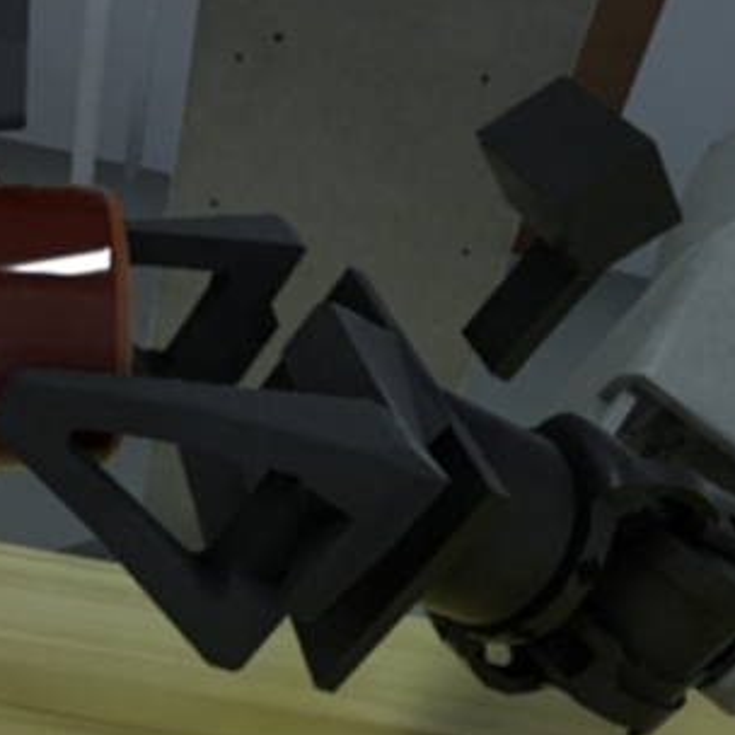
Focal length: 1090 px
Looking through the camera, point (25, 482) is about 1.84 m away.
Of point (368, 615) and point (417, 637), the one sitting further away is point (417, 637).
Of point (180, 574) and point (419, 264), the camera is closer to point (180, 574).
In camera coordinates, point (13, 724) has a depth of 0.52 m.
Point (25, 482) and point (419, 264) sit about 1.41 m from each other.
The distance separating point (180, 574) and point (197, 545) is roughly 0.48 m.
Measured in 3D, the distance from point (417, 637) to point (13, 724) is 0.24 m.
Point (197, 545) lies at roughly 0.70 m from the camera.
